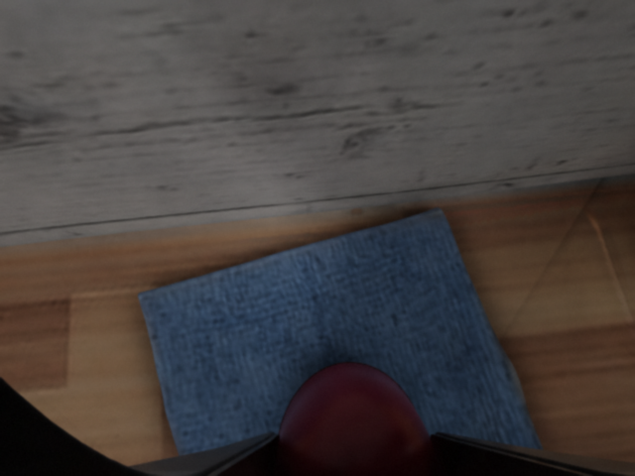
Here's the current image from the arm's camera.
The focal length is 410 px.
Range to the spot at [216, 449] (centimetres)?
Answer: 6.3
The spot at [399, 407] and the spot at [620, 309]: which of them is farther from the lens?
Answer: spot at [620, 309]
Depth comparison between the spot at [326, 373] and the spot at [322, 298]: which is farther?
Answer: spot at [322, 298]
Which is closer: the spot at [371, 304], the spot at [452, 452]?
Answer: spot at [452, 452]
